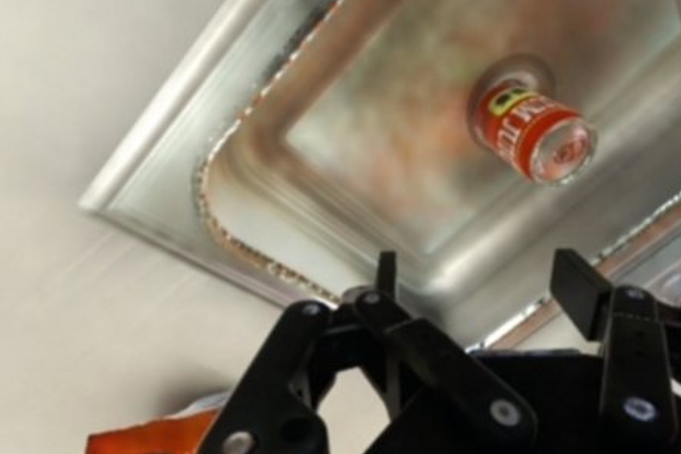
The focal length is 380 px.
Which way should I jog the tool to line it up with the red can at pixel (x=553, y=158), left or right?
Right, that's it.
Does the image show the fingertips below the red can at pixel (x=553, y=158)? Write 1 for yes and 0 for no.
1.
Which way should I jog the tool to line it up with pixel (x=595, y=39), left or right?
Right, that's it.
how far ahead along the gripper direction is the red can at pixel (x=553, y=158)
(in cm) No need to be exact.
Estimated 13 centimeters.
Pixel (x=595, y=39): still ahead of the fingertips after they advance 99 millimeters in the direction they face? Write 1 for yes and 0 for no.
1
